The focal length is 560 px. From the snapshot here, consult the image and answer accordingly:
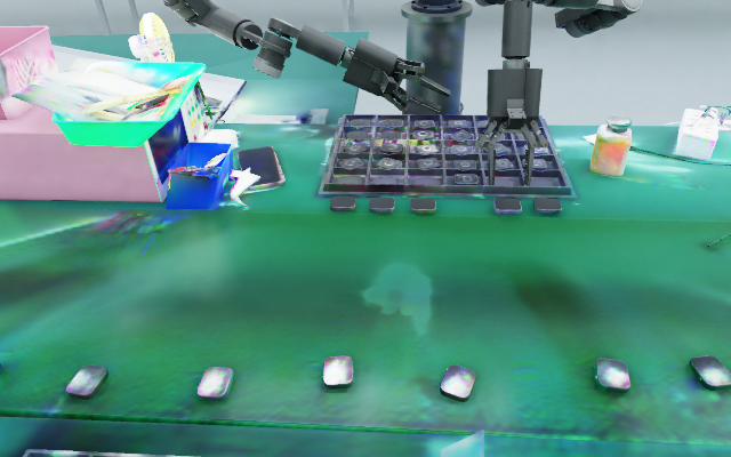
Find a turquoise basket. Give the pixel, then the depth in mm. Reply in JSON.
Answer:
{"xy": [96, 137], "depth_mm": 954}

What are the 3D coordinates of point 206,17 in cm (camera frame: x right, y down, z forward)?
(-35.2, -46.5, 123.7)

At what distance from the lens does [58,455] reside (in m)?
0.636

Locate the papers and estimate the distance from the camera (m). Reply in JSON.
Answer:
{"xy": [104, 83], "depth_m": 1.091}

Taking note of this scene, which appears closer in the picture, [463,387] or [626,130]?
[463,387]

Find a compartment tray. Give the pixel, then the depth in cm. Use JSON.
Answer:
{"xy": [350, 179], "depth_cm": 113.5}

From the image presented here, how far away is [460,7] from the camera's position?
144.7cm

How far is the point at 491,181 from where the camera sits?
100.0 cm

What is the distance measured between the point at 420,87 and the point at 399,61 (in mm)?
469

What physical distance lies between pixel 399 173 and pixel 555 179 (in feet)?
1.015

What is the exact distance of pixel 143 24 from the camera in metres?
1.146

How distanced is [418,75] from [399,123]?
0.740 ft

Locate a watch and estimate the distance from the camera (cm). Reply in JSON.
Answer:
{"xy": [431, 206], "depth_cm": 103.1}

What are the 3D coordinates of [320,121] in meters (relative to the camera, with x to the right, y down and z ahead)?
(-0.117, -0.277, 1.455)

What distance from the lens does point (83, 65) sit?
1.749 metres

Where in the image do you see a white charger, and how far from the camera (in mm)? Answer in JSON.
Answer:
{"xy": [704, 129], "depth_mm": 1151}

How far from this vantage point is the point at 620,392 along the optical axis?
2.284ft

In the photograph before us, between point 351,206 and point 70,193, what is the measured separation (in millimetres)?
555

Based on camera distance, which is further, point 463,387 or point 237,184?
point 237,184

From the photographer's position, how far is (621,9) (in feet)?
3.609

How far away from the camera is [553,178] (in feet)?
3.649
